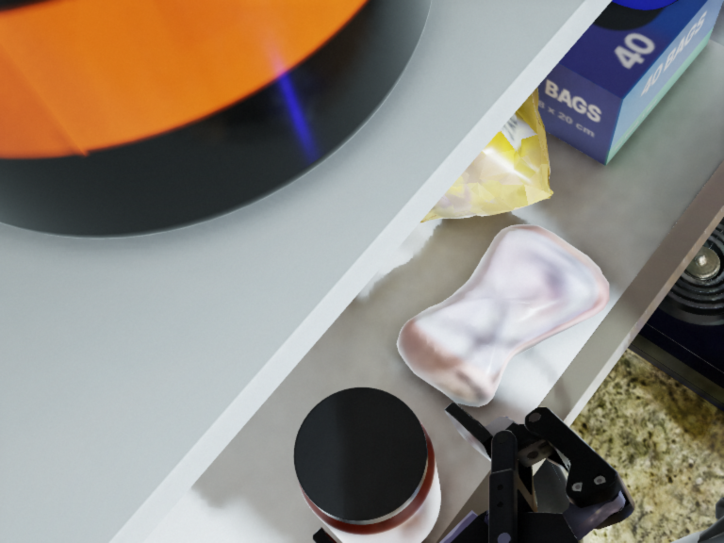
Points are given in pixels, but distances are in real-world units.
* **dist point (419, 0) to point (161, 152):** 92 mm
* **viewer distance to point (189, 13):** 179 mm
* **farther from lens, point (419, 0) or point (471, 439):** Point (471, 439)
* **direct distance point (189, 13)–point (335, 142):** 76 mm
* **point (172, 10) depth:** 176 mm
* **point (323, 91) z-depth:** 226 mm
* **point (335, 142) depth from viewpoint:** 247 mm
